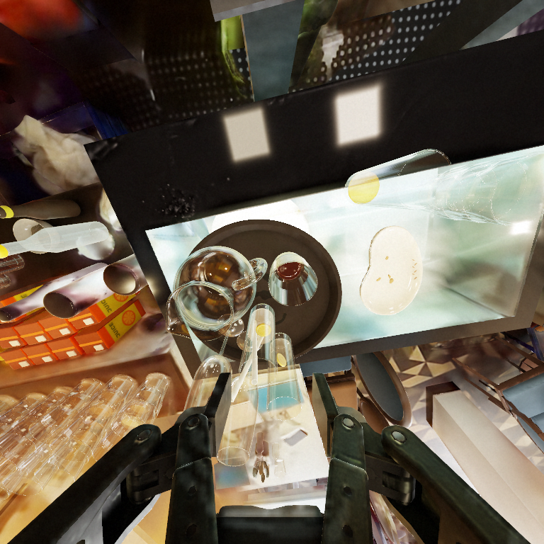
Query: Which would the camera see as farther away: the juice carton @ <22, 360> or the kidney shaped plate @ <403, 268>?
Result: The juice carton
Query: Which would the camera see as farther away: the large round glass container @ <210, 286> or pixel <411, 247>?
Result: Pixel <411, 247>
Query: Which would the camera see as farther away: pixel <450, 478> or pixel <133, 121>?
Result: Pixel <133, 121>
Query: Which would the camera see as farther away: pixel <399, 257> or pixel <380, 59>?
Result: Pixel <380, 59>
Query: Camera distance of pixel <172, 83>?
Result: 113 cm
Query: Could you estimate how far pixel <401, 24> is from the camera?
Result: 106 cm
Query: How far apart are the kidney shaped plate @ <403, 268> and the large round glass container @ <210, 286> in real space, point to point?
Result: 39 cm
